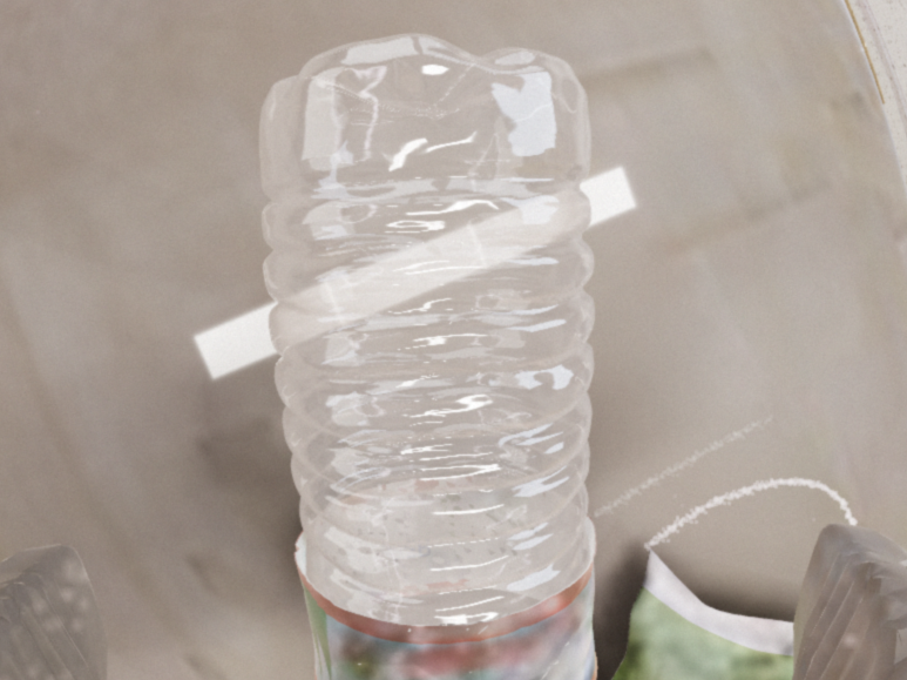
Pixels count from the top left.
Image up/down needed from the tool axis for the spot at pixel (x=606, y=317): Up.
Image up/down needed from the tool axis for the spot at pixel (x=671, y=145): Up.
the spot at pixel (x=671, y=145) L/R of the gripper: Right.
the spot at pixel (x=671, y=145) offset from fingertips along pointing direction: 79 millimetres.
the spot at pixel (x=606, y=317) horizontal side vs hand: Right.
